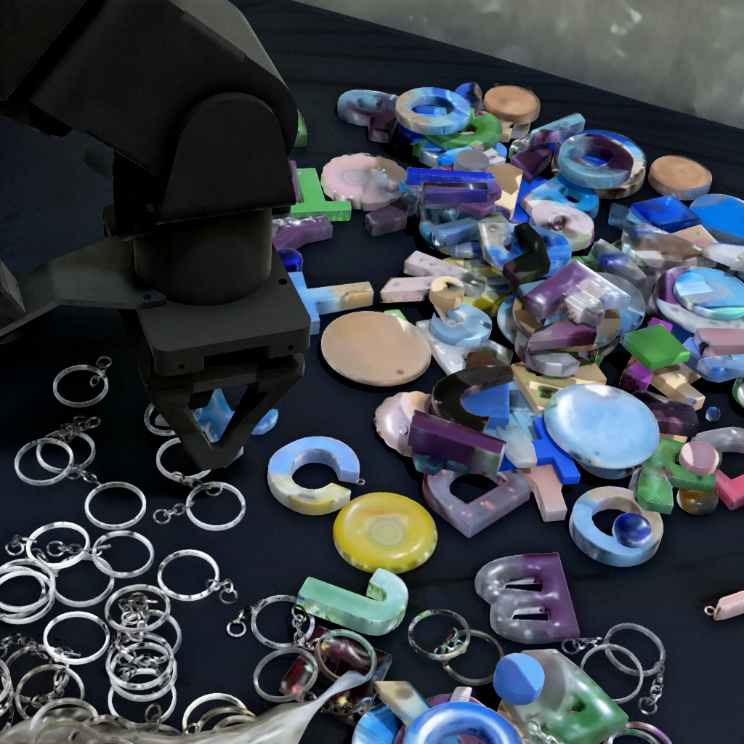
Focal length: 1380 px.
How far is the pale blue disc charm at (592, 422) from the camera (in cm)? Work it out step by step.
True size ≈ 5.8 cm
Edge pixels: (545, 407), (658, 444)
Size in pixels = √((658 - 545)² + (444 - 407)²) = 119 px
Distance = focal length × true size / size in pixels = 1380 × 5.8 / 119 = 67.3 cm
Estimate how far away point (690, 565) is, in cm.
65.4
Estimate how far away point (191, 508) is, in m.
0.652
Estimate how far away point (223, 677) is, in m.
0.585
